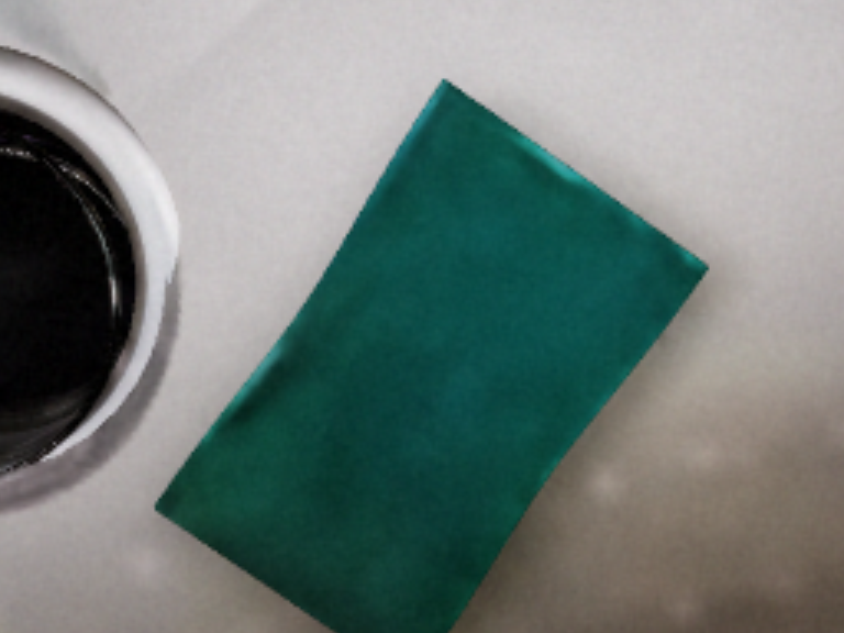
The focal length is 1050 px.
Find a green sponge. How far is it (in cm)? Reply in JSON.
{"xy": [502, 364], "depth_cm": 22.3}
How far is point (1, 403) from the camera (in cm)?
29.1
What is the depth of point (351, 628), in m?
0.228
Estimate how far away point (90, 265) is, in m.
0.303
